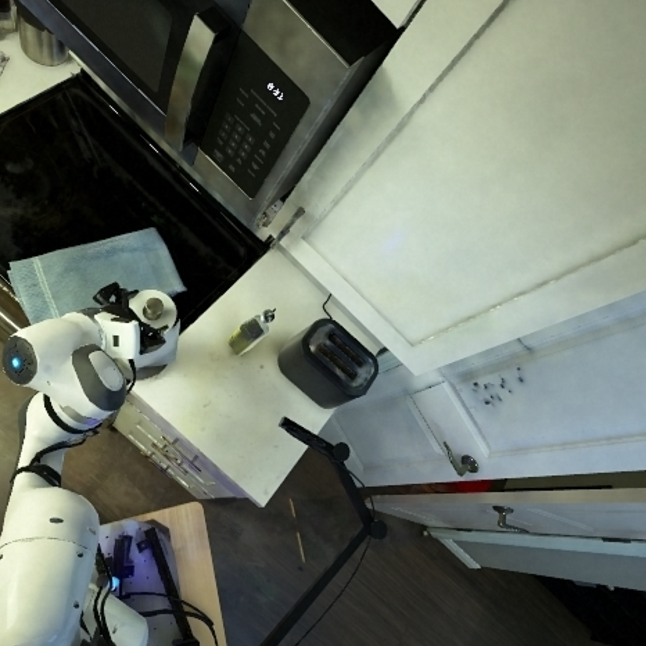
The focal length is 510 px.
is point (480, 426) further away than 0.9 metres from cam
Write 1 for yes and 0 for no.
1
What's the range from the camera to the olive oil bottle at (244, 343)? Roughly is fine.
1.4 metres
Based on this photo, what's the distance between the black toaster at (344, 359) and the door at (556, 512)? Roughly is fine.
0.8 metres
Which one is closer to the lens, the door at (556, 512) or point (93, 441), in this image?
the door at (556, 512)
